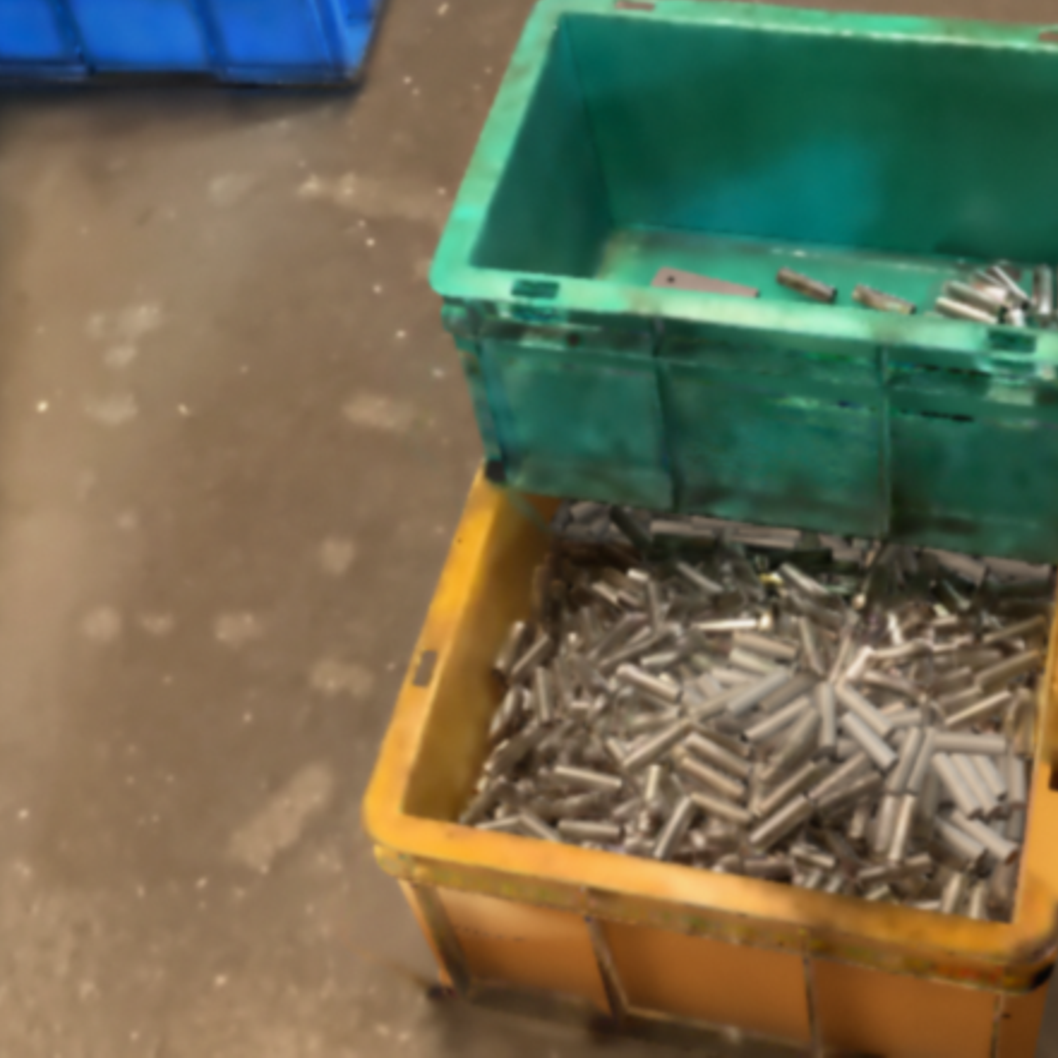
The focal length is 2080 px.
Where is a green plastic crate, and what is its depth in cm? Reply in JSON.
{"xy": [723, 394], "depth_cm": 95.5}
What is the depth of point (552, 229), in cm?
104.6
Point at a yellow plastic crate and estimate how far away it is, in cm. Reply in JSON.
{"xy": [771, 975], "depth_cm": 95.7}
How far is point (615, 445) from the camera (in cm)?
101.0
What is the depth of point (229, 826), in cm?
113.6
